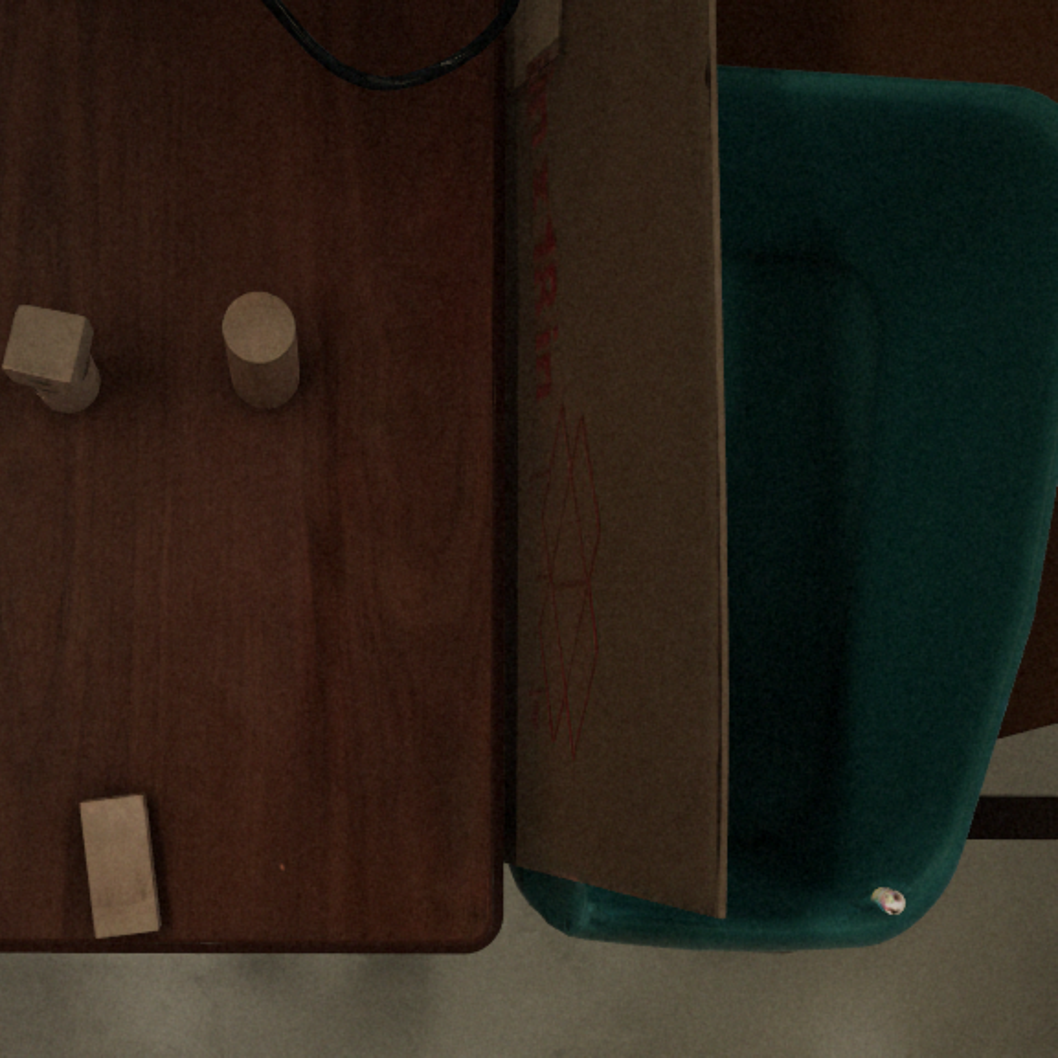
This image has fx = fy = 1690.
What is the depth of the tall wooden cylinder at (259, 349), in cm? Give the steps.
Physical size ≈ 3.1 cm
Edges: (225, 353), (297, 346)
Apparent size = √((297 - 225)² + (353 - 346)²) = 72 px
Depth = focal length · physical size / apparent size = 1690 · 3.1 / 72 = 72.8 cm
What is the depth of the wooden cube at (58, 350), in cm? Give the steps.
Physical size ≈ 3.5 cm
Edges: (7, 340), (87, 357)
Apparent size = √((87 - 7)² + (357 - 340)²) = 82 px
Depth = focal length · physical size / apparent size = 1690 · 3.5 / 82 = 72.1 cm
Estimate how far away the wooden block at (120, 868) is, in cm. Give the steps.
Physical size ≈ 6.0 cm
Edges: (112, 797), (128, 934)
Apparent size = √((128 - 112)² + (934 - 797)²) = 138 px
Depth = focal length · physical size / apparent size = 1690 · 6.0 / 138 = 73.5 cm
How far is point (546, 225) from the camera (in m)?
0.79
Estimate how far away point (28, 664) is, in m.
0.77
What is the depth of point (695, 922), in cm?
74.2
